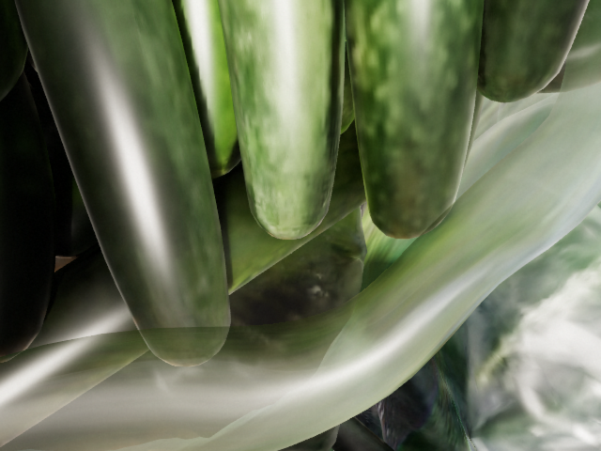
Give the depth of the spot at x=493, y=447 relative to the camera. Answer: Roughly 0.309m.
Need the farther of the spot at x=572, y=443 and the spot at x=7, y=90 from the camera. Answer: The spot at x=572, y=443 lies farther out.
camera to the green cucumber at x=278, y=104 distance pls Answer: 0.144m, roughly.
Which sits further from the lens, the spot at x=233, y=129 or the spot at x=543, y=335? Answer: The farther one is the spot at x=543, y=335.
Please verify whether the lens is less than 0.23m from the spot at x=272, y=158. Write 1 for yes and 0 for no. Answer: 1
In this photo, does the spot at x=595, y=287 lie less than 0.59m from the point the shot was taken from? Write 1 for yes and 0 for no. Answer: 1
